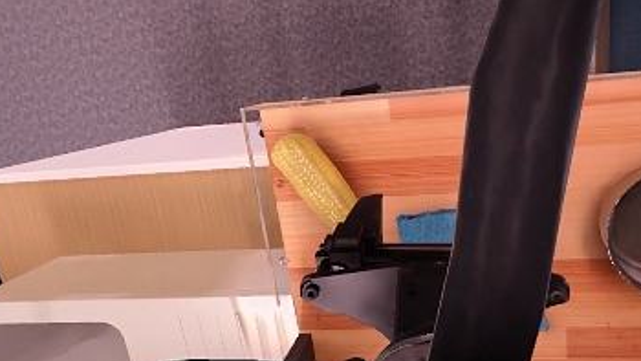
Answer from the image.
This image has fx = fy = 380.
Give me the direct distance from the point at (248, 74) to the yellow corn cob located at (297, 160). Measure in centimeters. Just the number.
67.0
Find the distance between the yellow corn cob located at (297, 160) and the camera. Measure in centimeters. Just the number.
29.0
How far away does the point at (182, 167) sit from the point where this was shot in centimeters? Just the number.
51.2
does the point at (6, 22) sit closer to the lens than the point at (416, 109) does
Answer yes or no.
No
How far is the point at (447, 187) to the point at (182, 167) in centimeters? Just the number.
33.8
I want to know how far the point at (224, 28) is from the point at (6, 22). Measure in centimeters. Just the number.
53.3
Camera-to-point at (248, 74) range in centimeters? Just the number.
90.7
